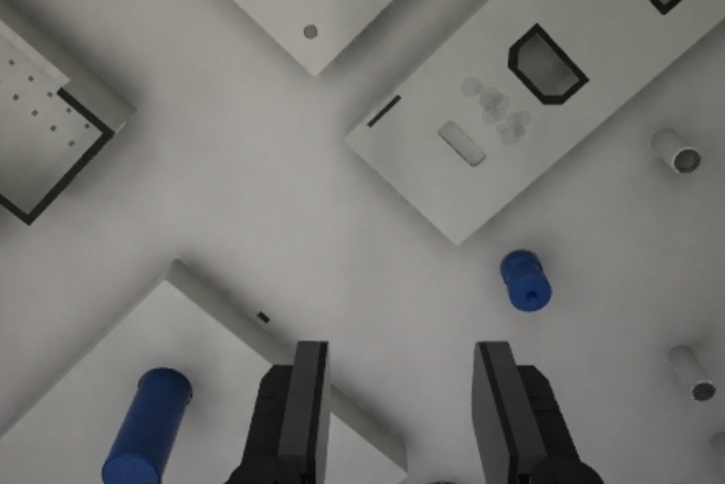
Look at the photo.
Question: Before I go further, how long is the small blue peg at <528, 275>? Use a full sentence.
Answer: Lengthwise, the small blue peg at <528, 275> comes in at around 1.9 centimetres.

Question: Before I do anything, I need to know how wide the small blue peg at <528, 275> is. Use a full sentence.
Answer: A gripper closing on the small blue peg at <528, 275> needs an opening of about 1.1 centimetres.

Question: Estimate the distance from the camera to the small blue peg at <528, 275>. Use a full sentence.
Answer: Measured from the camera, the small blue peg at <528, 275> is 21.4 centimetres away.

